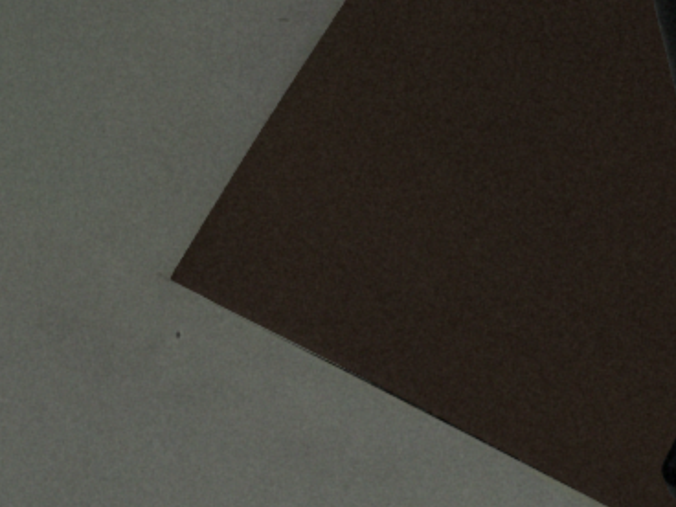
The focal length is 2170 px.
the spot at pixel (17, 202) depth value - 1.89 m
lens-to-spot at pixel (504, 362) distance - 1.72 m
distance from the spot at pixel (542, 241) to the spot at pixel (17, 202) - 0.46 m
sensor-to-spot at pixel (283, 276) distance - 1.80 m
